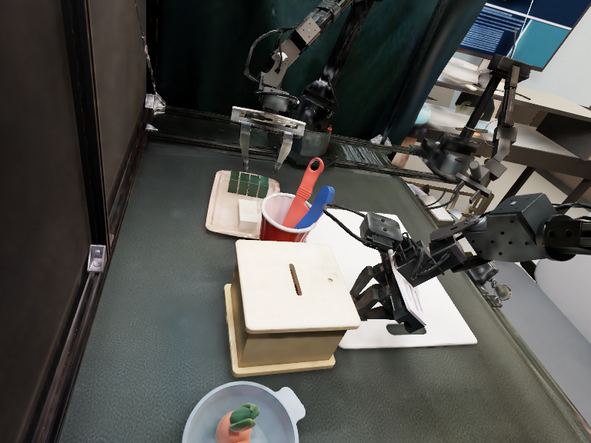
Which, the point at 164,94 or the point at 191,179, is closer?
the point at 191,179

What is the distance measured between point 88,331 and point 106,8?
1.488 ft

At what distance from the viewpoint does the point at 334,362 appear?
0.499 m

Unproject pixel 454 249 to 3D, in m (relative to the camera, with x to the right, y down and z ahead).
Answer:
(0.205, 0.036, 0.443)

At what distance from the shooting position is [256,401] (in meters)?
0.417

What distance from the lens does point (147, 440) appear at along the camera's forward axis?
0.378 metres

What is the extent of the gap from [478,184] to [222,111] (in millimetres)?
777

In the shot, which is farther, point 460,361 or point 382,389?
point 460,361

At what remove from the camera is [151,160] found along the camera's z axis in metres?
0.794

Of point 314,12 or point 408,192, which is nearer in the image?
point 314,12

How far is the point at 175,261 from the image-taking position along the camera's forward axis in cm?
58.3

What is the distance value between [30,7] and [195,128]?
0.706m

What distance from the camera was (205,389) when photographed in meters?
0.435

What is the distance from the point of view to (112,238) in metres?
0.553

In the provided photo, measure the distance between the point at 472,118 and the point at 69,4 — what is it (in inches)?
41.85

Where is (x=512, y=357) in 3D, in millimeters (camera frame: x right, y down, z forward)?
(386, 242, 612)

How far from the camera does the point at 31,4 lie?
0.910ft

